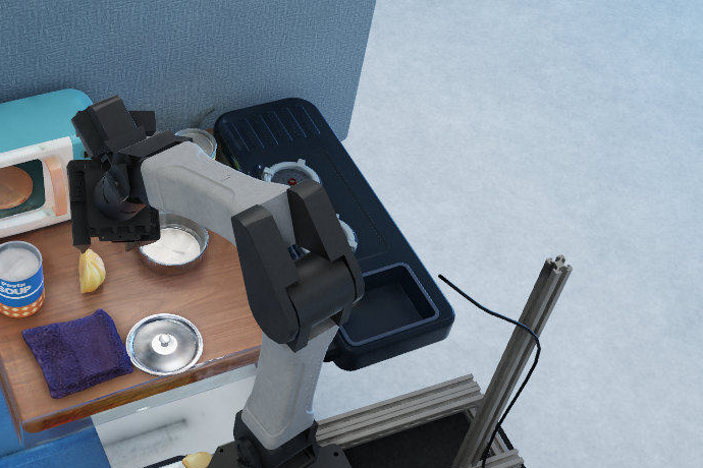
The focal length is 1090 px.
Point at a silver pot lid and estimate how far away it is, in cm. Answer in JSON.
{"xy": [178, 347], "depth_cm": 141.3}
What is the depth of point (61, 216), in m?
1.51
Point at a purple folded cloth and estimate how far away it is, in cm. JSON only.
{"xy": [91, 362], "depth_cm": 137.0}
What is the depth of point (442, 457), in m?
1.42
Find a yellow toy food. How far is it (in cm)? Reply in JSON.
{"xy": [87, 269], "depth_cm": 142.2}
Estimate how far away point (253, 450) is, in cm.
117.9
